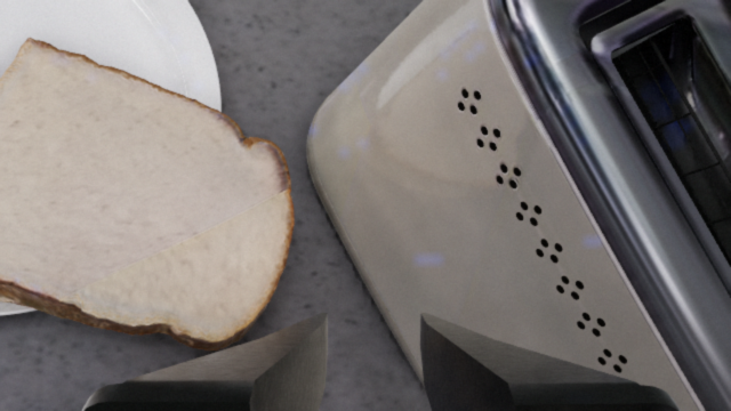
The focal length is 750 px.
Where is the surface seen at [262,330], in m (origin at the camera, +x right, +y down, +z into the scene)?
(-0.048, 0.058, 0.348)

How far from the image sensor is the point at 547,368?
13.6 cm

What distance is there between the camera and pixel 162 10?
35.5cm

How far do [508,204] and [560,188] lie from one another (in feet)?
0.084

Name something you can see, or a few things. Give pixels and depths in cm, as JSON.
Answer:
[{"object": "bread slice", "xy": [176, 216], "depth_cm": 30.5}]

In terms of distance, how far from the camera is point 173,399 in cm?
12.1

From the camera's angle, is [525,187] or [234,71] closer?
[525,187]

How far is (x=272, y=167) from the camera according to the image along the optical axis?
1.063 ft

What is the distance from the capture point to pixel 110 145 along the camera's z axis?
30.9 cm

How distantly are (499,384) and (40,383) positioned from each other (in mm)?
237

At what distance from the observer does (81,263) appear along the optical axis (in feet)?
0.937

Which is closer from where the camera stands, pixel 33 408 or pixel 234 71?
pixel 33 408

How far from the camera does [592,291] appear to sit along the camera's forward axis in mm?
237

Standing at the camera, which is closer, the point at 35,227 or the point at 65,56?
the point at 35,227

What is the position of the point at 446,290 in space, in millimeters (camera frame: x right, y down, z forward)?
(33, 35, 306)

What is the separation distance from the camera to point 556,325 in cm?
25.9

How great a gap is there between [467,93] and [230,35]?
17.4 cm

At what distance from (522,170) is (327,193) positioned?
13.4 centimetres
